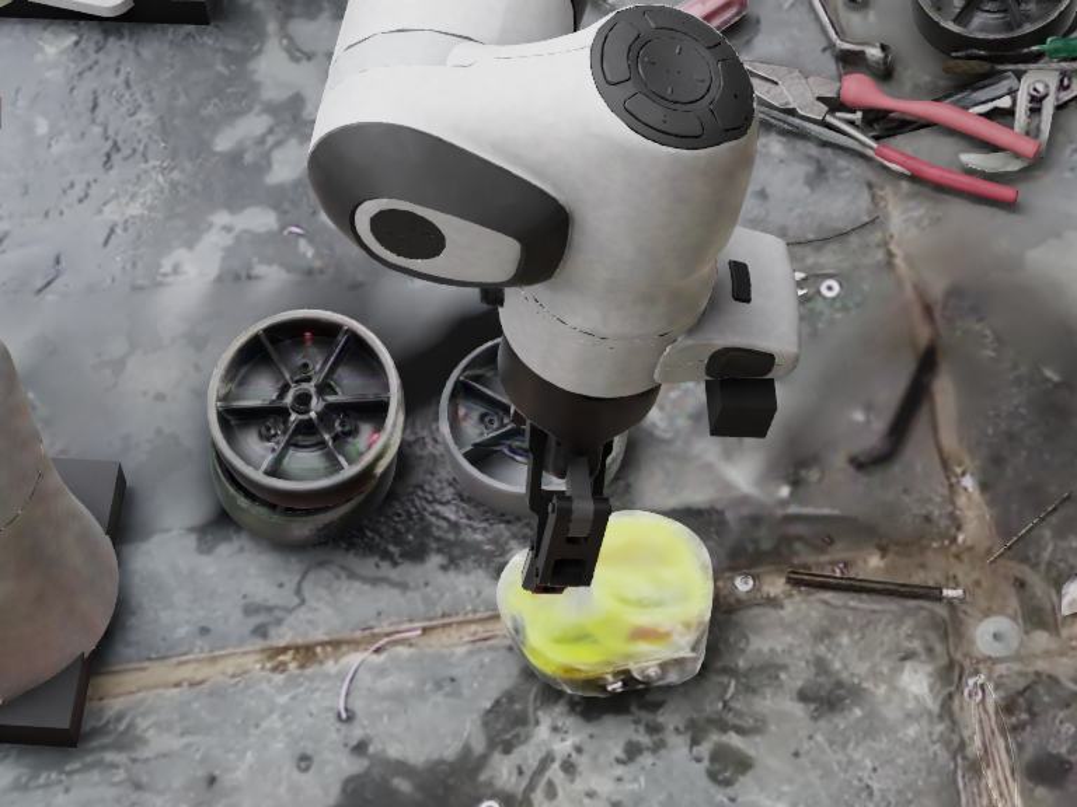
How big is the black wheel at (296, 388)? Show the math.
Real size ≈ 11.3 cm
Edges: (262, 320), (351, 497)
Apparent size = sqrt((351 - 262)^2 + (497 - 320)^2) = 198 px
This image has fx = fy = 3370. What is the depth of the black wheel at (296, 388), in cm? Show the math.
Depth = focal length * real size / apparent size = 3370 * 11.3 / 198 = 192.3 cm
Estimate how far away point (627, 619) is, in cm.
183.3
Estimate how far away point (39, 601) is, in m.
1.820
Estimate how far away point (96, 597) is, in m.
1.866
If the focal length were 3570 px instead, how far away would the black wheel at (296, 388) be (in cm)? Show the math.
Depth = focal length * real size / apparent size = 3570 * 11.3 / 198 = 203.7 cm
